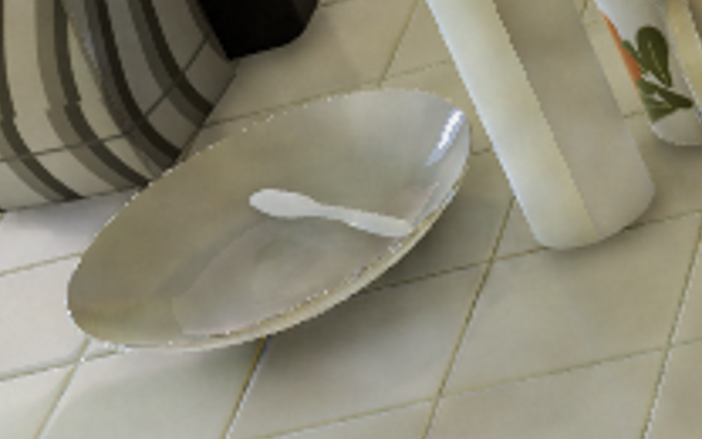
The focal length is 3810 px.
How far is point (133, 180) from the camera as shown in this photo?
2012 millimetres

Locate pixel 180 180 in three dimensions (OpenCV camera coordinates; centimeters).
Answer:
(-8.6, -2.0, 193.8)

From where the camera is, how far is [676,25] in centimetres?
173.0

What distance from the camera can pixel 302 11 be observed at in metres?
2.099

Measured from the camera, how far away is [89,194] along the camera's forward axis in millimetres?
2027

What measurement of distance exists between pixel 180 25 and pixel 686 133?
1.182ft

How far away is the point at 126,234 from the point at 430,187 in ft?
0.551

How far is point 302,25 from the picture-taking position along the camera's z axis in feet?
6.878

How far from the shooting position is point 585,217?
68.80 inches

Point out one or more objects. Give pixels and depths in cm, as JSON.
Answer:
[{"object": "white knife", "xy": [271, 197], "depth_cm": 190.6}, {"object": "striped box", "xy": [65, 109], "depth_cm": 199.8}, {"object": "white paper towel roll", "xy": [528, 86], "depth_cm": 171.7}, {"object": "plate", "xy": [207, 271], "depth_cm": 188.1}]

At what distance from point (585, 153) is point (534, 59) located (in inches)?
2.12

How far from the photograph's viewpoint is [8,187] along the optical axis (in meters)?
2.046

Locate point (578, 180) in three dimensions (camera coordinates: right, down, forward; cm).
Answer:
(10.4, -1.8, 174.0)

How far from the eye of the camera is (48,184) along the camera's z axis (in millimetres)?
2033
